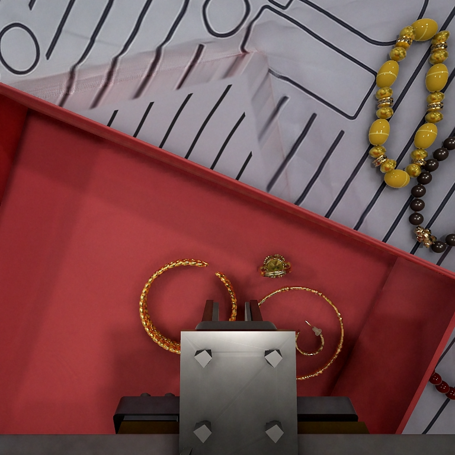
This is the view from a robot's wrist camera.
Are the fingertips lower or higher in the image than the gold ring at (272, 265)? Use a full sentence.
In the image, the fingertips appear lower than the gold ring at (272, 265).

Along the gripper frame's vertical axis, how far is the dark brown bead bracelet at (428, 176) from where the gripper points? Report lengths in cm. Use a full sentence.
The gripper's vertical error to the dark brown bead bracelet at (428, 176), expressed in its own frame, is 7 centimeters up.

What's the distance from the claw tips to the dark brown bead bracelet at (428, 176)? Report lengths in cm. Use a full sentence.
Measured from the fingertips, the dark brown bead bracelet at (428, 176) is 14 centimeters away.

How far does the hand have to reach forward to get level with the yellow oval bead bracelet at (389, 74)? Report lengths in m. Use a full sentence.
Measured along the approach axis, the fingertips are short of the yellow oval bead bracelet at (389, 74) by 0.03 meters.

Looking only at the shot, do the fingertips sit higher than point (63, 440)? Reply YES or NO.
YES.

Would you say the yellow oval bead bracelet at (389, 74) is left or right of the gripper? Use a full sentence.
From the hand's current position, the yellow oval bead bracelet at (389, 74) is to the right.

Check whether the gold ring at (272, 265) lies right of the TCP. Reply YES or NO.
YES.

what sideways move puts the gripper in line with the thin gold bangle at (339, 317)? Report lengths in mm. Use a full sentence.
To be in line with the thin gold bangle at (339, 317), the fingertips should slide 66 millimeters to the right.

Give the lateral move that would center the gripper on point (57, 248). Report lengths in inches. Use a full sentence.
The off-center distance of point (57, 248) from the gripper centerline is 4 inches to the left.

